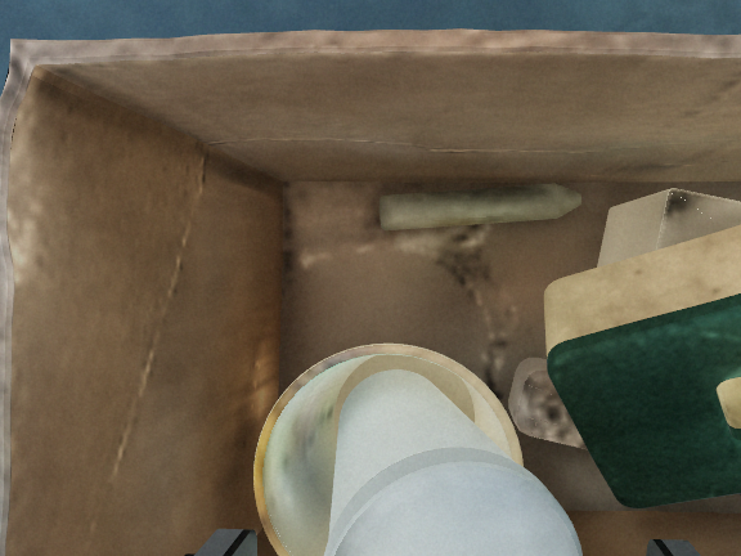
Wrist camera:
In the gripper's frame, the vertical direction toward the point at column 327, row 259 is up.
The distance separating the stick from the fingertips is 14 cm.
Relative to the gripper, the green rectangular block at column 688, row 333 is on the right.
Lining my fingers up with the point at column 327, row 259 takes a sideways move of 5 cm left.
